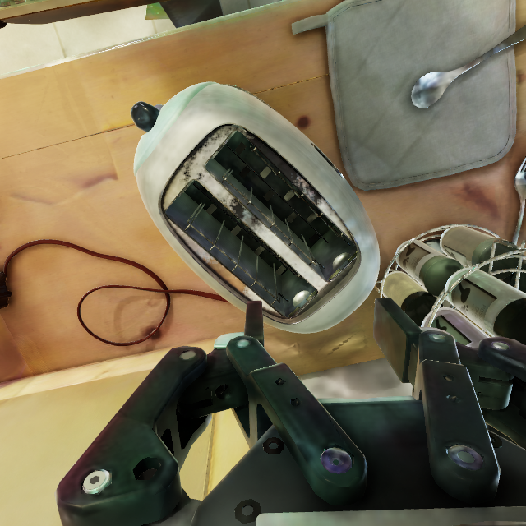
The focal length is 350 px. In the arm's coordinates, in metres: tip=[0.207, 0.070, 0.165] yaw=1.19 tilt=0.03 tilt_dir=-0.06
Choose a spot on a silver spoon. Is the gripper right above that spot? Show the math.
Silver spoon: at (440, 81)
Going straight down, the gripper lands at: (281, 215)
Offset right in the image ≈ 0.188 m
Offset up in the image ≈ 0.140 m
Image right, in the arm's axes = (cos(yaw), sin(yaw)) = (cos(1.19), sin(1.19)) = (0.372, 0.928)
Image up, in the arm's axes = (-sin(yaw), cos(yaw)) = (-0.928, 0.372)
Move = offset right × image right + offset up × image up = 0.188 × (0.372, 0.928) + 0.140 × (-0.928, 0.372) = (-0.060, 0.227) m
New position = tip + move = (0.207, 0.070) + (-0.060, 0.227) = (0.147, 0.297) m
Length of the move = √((-0.060)² + 0.227²) = 0.235 m
Lined up (within 0.02 m)? 0.235 ≥ 0.02, so no
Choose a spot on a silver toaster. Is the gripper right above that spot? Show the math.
Silver toaster: at (238, 159)
Going straight down, the gripper lands at: (281, 215)
Offset right in the image ≈ -0.046 m
Offset up in the image ≈ 0.062 m
Image right, in the arm's axes = (cos(yaw), sin(yaw)) = (cos(1.19), sin(1.19)) = (0.372, 0.928)
Image up, in the arm's axes = (-sin(yaw), cos(yaw)) = (-0.928, 0.372)
Move = offset right × image right + offset up × image up = -0.046 × (0.372, 0.928) + 0.062 × (-0.928, 0.372) = (-0.075, -0.020) m
New position = tip + move = (0.207, 0.070) + (-0.075, -0.020) = (0.132, 0.050) m
Length of the move = √((-0.075)² + (-0.020)²) = 0.078 m
Lined up (within 0.02 m)? 0.078 ≥ 0.02, so no
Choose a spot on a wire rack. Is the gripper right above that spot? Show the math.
Wire rack: at (440, 301)
Going straight down, the gripper lands at: (281, 215)
Offset right in the image ≈ 0.135 m
Offset up in the image ≈ -0.060 m
Image right, in the arm's axes = (cos(yaw), sin(yaw)) = (cos(1.19), sin(1.19)) = (0.372, 0.928)
Image up, in the arm's axes = (-sin(yaw), cos(yaw)) = (-0.928, 0.372)
Move = offset right × image right + offset up × image up = 0.135 × (0.372, 0.928) + (-0.060) × (-0.928, 0.372) = (0.106, 0.103) m
New position = tip + move = (0.207, 0.070) + (0.106, 0.103) = (0.313, 0.173) m
Length of the move = √(0.106² + 0.103²) = 0.148 m
Lined up (within 0.02 m)? 0.148 ≥ 0.02, so no
